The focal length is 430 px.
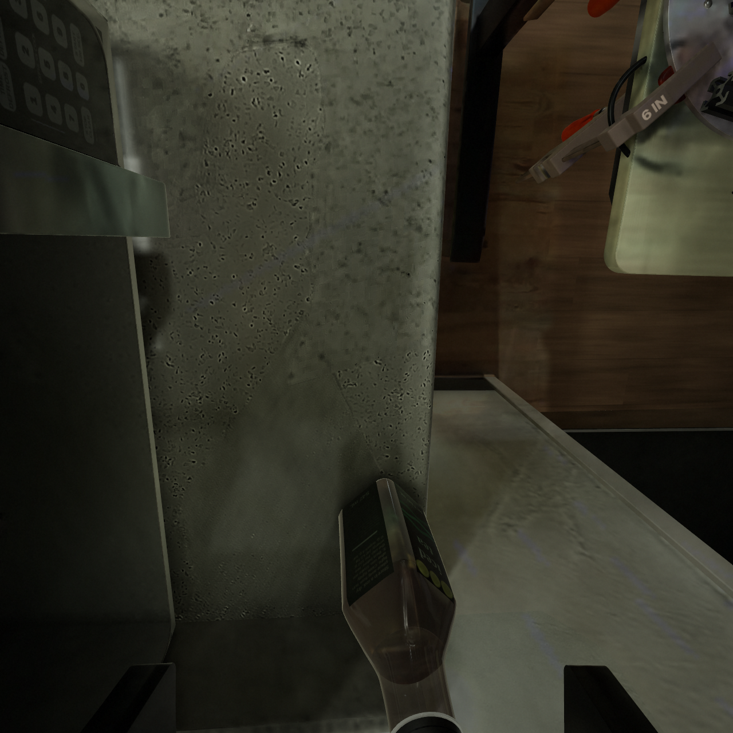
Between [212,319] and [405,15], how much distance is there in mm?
261

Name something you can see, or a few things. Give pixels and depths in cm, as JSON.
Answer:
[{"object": "brown bottle", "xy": [390, 552], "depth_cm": 29.9}]

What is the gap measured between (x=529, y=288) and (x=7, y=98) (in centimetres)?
123.7

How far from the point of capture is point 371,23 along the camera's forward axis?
297 mm

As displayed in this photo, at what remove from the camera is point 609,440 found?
1398mm

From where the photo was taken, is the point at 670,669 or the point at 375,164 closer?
the point at 375,164

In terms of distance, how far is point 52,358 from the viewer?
20.6 cm

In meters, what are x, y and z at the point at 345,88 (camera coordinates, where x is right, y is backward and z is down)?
(-0.015, -0.307, -0.200)

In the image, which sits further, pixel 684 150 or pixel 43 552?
pixel 684 150

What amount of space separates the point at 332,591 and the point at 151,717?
400 millimetres

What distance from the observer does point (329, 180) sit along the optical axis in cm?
32.3

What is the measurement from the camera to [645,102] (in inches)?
13.58

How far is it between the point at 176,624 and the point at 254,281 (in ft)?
1.138

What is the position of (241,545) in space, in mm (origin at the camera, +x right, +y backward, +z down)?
(-118, -405, 170)

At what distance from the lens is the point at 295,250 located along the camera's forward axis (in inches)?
13.19

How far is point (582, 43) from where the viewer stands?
1.076 meters

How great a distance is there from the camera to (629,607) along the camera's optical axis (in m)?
0.479

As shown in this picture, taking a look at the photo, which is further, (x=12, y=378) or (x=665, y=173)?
(x=665, y=173)
